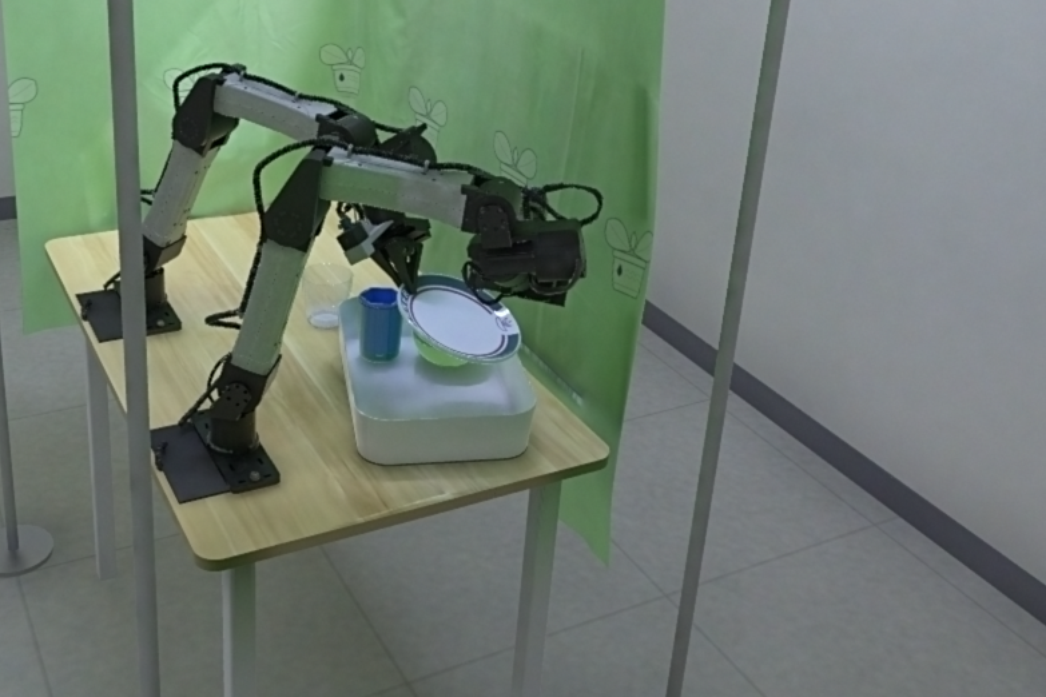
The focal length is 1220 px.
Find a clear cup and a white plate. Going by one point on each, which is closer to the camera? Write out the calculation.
Clear cup: at (322, 295), depth ~ 199.6 cm
White plate: at (462, 338), depth ~ 171.3 cm
Compare the depths: 171.3 < 199.6
Answer: white plate
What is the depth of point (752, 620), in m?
2.520
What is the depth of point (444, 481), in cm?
165.2
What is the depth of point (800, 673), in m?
2.386
